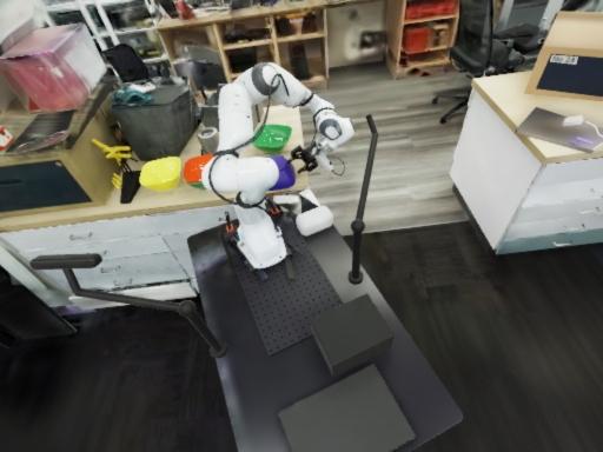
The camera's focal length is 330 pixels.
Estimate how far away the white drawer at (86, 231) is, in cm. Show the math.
Actual span ≈ 75.8 cm
Opposite edges: (10, 241), (154, 223)
Apparent span = √((154 − 10)² + (241 − 223)²) = 145 px
Depth = focal length × actual span ÷ apparent span = 330 × 75.8 ÷ 145 = 172.5 cm
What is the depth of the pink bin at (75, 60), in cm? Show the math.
Actual span ≈ 49.3 cm
Opposite edges: (18, 97), (94, 42)
Apparent span = √((94 − 18)² + (97 − 42)²) = 94 px
Depth = focal length × actual span ÷ apparent span = 330 × 49.3 ÷ 94 = 173.1 cm
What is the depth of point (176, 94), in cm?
177.7
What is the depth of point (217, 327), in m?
1.148
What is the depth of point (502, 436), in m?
1.560
